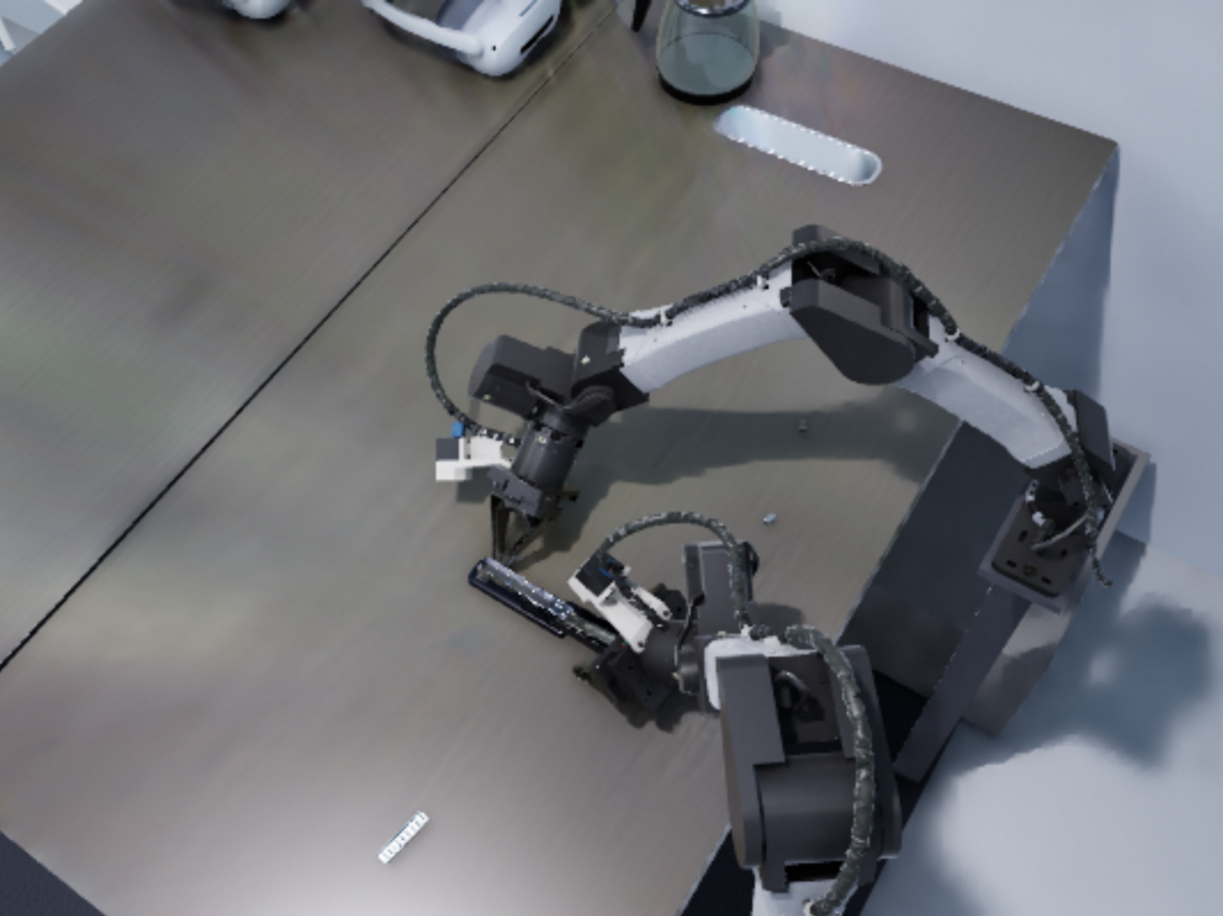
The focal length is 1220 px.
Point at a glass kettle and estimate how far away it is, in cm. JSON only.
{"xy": [689, 42], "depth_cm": 155.9}
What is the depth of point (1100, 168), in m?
1.52
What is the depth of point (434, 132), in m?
1.64
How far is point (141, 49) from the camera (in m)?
1.78
